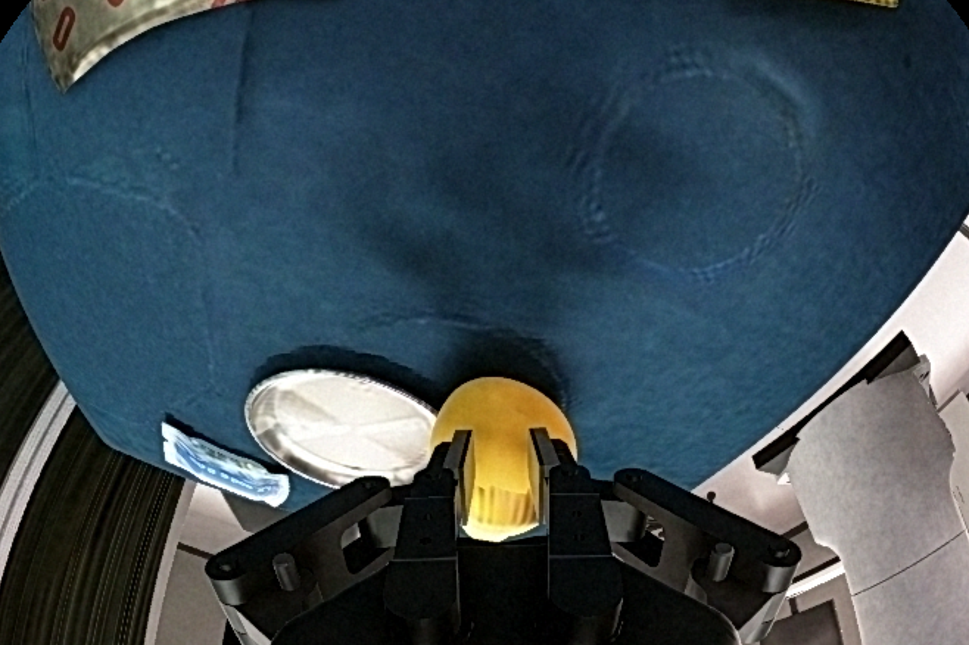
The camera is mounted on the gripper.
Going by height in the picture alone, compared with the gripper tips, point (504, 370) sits higher.
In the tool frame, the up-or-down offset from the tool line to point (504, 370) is 2.1 cm up.
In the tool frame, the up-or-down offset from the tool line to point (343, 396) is 0.3 cm up.
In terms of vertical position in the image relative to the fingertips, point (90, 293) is further up.
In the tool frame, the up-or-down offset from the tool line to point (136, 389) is 0.1 cm up.
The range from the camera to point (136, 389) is 22.5 cm.
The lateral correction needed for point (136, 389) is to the left.
